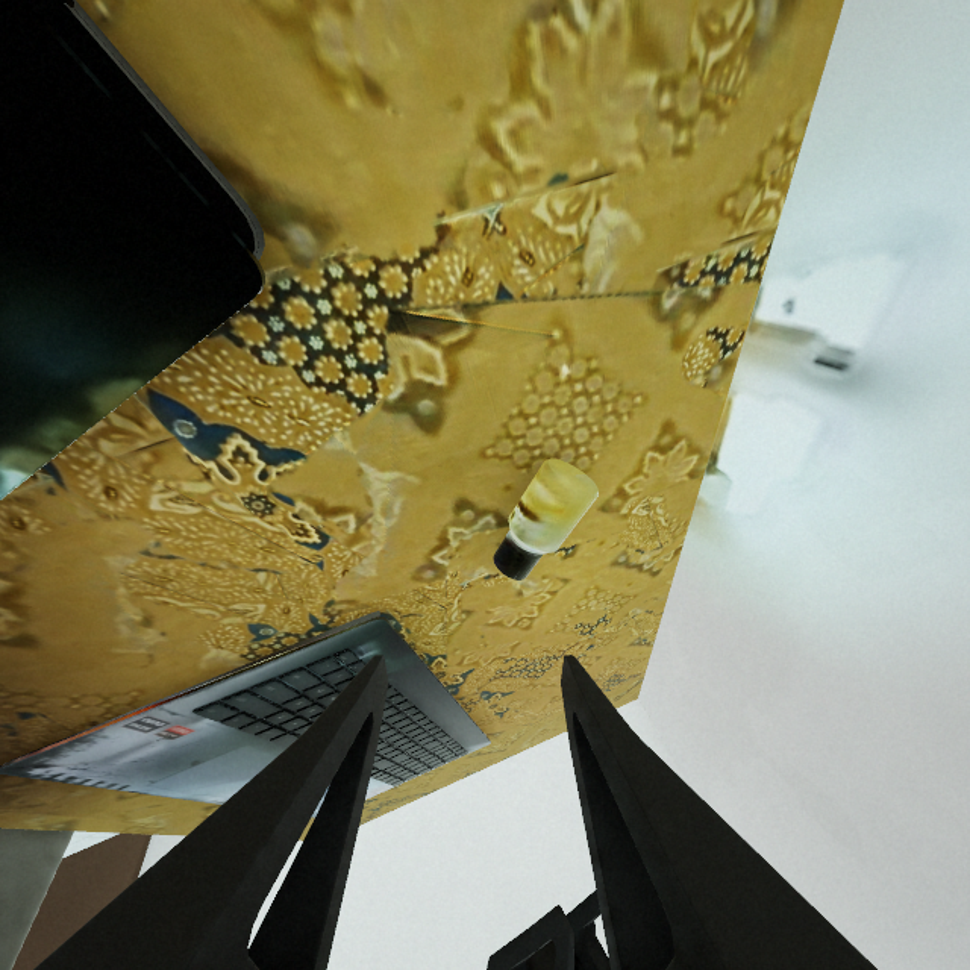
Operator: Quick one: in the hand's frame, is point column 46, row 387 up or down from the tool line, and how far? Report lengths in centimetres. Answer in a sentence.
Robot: In the end effector's frame, the vertical correction needed to align with point column 46, row 387 is 8.8 cm up.
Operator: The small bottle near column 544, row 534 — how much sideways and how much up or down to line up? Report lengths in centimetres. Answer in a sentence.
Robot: Relative to where the gripper currently aims, the small bottle near column 544, row 534 lies 3.4 cm right and 0.8 cm up.
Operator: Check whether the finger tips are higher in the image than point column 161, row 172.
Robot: No.
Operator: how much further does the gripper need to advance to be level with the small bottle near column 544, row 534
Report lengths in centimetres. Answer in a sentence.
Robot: Along the gripper's pointing direction, the small bottle near column 544, row 534 lies ahead of the fingertips by 6.9 cm.
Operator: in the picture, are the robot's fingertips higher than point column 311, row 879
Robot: Yes.
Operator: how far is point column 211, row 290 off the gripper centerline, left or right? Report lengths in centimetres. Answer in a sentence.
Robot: Seen from the wrist camera, point column 211, row 290 is offset from the fingertips by 6.8 cm left.
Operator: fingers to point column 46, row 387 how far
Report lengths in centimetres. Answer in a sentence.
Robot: The gap between the jaw tips and point column 46, row 387 is about 14.4 cm.
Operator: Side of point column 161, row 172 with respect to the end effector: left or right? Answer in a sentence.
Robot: From the hand's current position, point column 161, row 172 is to the left.
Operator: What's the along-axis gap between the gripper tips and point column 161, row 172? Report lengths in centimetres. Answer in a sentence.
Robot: The remaining forward travel before the fingers are even with point column 161, row 172 is 1.7 cm.
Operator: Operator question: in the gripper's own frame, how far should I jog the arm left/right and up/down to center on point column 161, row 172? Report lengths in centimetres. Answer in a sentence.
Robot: To line the gripper up with point column 161, row 172 in its own frame, it should move 6.7 cm left and 13.3 cm up.
